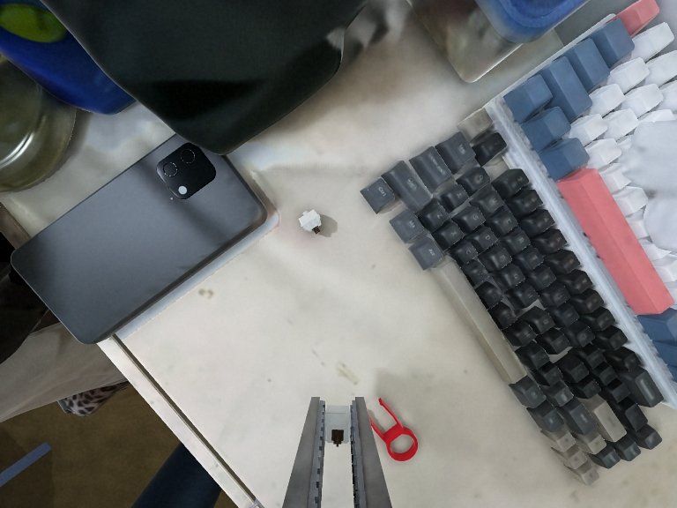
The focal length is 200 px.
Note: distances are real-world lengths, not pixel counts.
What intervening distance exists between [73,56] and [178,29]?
9.6cm

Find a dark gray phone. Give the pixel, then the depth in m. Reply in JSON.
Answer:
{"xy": [102, 279], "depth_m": 0.140}

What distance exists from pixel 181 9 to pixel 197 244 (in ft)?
0.38

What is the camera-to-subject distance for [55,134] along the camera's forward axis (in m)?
0.14

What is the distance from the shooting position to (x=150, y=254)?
0.14m

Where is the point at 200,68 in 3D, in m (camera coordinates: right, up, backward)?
(-0.066, 0.088, -0.095)

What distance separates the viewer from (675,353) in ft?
0.47

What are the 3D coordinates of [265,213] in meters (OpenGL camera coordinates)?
(-0.054, 0.030, -0.146)

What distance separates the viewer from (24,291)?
15.6cm

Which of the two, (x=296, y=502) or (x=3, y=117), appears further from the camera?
(x=3, y=117)

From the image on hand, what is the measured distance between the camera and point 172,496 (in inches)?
15.28

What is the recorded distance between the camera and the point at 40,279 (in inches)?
5.42

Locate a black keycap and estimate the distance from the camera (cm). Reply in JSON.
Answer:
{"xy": [517, 208], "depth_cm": 15.7}

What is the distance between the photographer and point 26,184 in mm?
143

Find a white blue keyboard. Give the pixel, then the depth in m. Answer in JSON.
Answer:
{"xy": [557, 118], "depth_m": 0.131}

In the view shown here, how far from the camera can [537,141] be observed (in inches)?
5.40

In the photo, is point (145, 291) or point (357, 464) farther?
point (145, 291)

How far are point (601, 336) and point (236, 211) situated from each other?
306 mm
